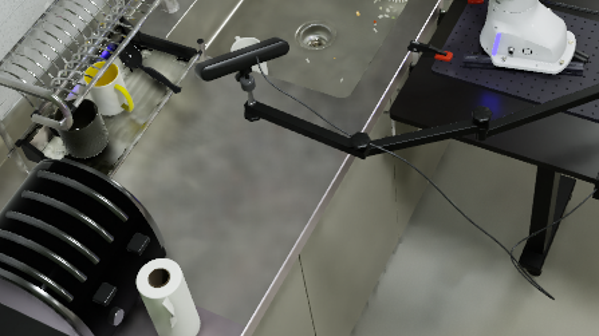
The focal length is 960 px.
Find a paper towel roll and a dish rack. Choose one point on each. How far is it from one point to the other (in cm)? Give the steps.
Paper towel roll: at (165, 300), depth ≈ 175.5 cm
Dish rack: at (46, 147), depth ≈ 220.4 cm
Gap in the image plane ≈ 43.9 cm
Depth gap = 220.4 - 175.5 = 44.9 cm
Straight-line distance = sqrt(gap in the image plane^2 + depth gap^2) = sqrt(43.9^2 + 44.9^2) = 62.8 cm
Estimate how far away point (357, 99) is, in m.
2.291
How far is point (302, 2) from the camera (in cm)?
278.0
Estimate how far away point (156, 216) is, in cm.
211.2
